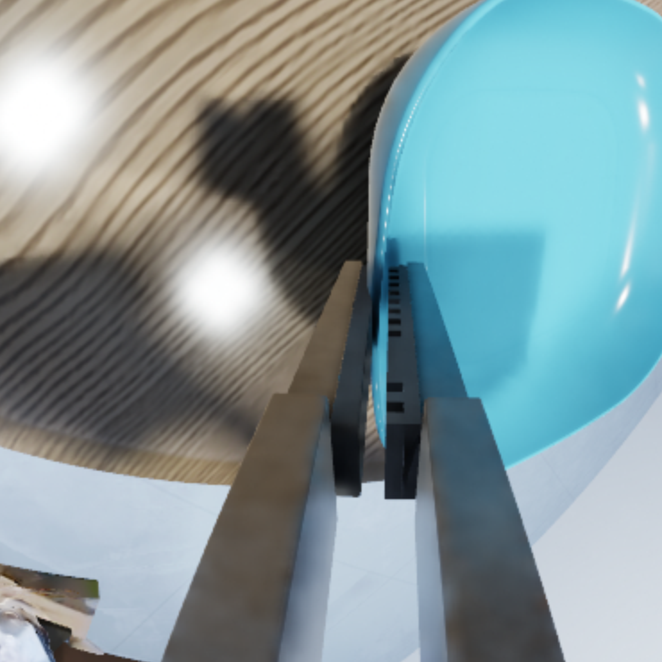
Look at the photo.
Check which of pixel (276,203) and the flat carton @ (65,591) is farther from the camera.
The flat carton @ (65,591) is the more distant one.
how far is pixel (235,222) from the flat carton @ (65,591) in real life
Just about 132.3 centimeters.
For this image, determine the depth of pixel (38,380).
That's 11.5 centimeters.
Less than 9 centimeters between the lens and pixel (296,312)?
no
